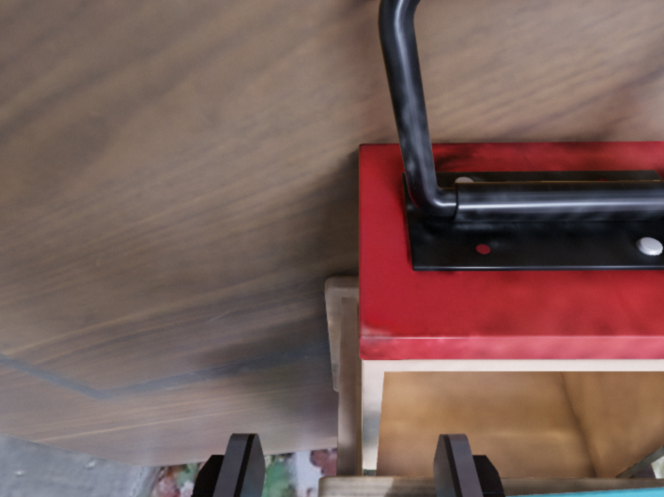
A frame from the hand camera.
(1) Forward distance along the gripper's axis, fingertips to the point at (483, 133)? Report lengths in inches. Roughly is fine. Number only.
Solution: 4
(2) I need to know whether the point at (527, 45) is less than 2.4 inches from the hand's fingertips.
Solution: no
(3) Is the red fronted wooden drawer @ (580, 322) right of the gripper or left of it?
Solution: right
